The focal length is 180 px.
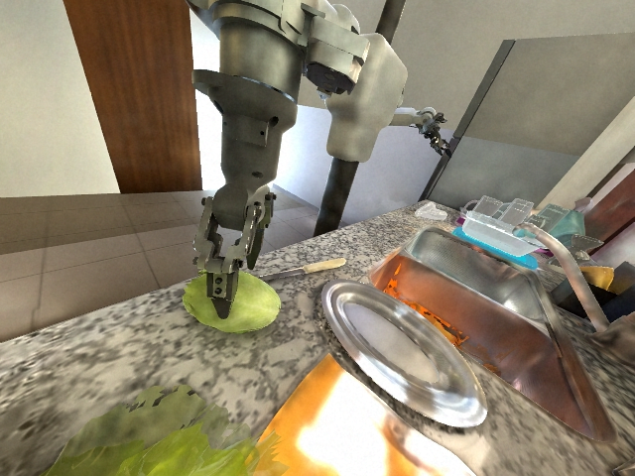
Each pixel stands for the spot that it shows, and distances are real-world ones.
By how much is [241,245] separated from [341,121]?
2.586ft

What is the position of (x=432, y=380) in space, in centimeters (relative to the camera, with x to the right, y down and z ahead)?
(13.6, 16.9, 21.9)

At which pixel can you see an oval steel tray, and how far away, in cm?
[350,305], 29.0 cm

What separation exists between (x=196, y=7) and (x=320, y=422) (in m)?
0.329

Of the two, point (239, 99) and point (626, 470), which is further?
point (626, 470)

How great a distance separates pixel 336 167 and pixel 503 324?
0.763 m

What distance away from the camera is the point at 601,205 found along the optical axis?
72.1 cm

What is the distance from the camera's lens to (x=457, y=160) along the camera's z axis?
3.715 feet

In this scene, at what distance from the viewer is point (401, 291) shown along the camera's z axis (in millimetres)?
561

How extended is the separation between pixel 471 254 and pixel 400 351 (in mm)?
678

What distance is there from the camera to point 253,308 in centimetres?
19.8

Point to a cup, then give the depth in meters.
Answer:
(489, 208), 0.826 meters

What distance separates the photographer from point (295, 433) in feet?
0.496

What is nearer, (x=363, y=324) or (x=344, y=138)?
(x=363, y=324)

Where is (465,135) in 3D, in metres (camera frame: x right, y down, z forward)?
(0.870, -0.602, 1.084)

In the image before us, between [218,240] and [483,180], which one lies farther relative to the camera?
[483,180]

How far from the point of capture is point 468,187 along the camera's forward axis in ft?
3.700

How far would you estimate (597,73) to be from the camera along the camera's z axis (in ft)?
2.537

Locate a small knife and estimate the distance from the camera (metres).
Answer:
(315, 268), 0.336 metres

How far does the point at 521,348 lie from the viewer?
399mm
